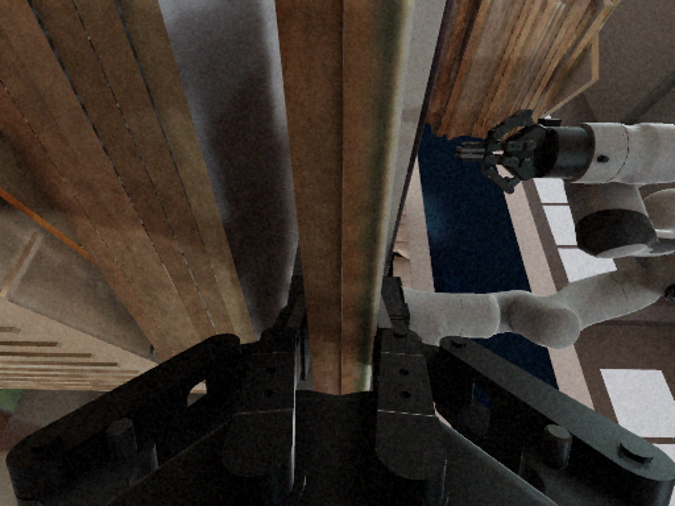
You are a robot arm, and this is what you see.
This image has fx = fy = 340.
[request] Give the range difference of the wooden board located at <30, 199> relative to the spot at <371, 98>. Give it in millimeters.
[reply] 70
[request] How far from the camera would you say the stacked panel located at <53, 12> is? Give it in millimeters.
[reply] 102
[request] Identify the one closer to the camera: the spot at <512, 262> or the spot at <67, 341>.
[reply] spot at <67, 341>
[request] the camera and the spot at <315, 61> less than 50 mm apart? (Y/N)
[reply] N
